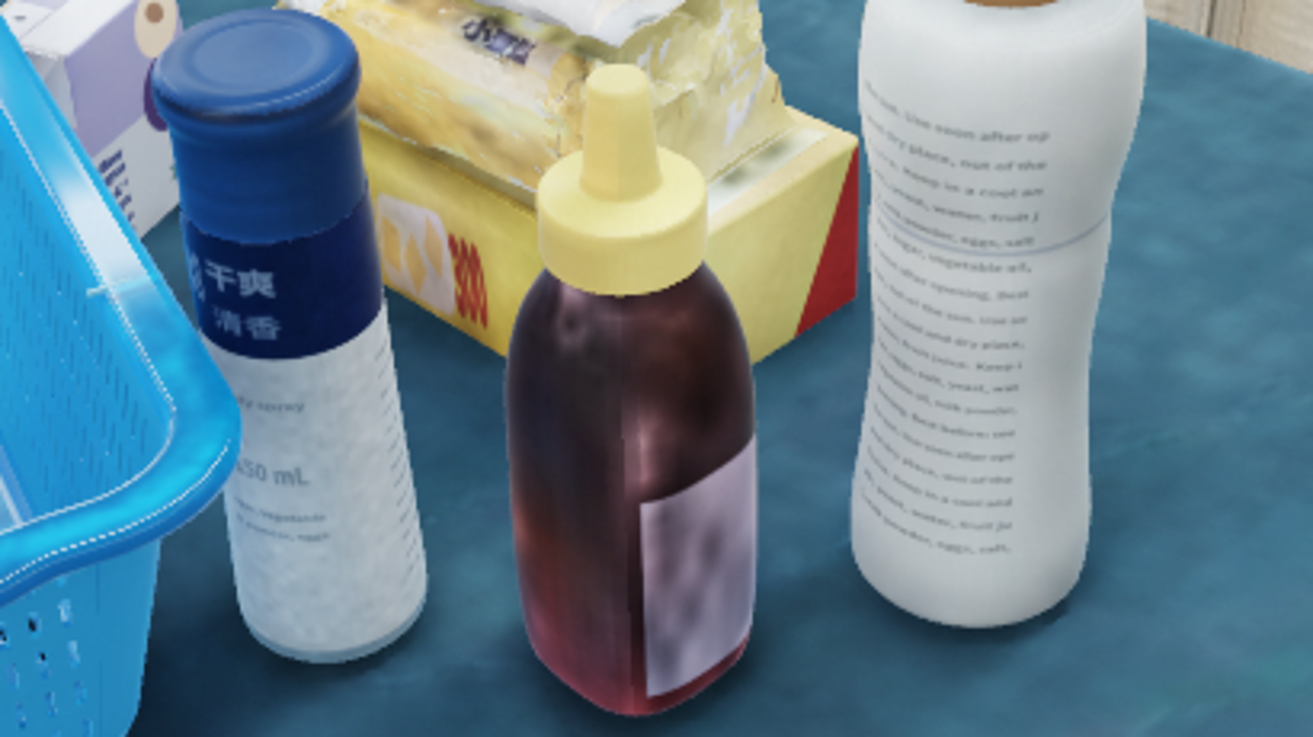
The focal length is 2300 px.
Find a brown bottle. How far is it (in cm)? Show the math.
Location: (590, 552)
Edge pixels: (509, 493), (758, 484)
Apparent span = sqrt((758 - 509)^2 + (493 - 484)^2) = 249 px
Physical span ≈ 6.2 cm
Depth = focal length * physical span / apparent span = 2300 * 6.2 / 249 = 57.3 cm
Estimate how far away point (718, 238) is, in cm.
67.0
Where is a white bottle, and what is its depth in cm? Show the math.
Location: (1000, 504)
Edge pixels: (871, 263), (1104, 271)
Apparent span = sqrt((1104 - 871)^2 + (271 - 263)^2) = 233 px
Physical span ≈ 5.6 cm
Depth = focal length * physical span / apparent span = 2300 * 5.6 / 233 = 55.3 cm
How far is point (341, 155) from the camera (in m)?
0.537
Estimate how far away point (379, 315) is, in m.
0.571
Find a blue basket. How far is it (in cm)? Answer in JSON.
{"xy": [40, 241], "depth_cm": 64.1}
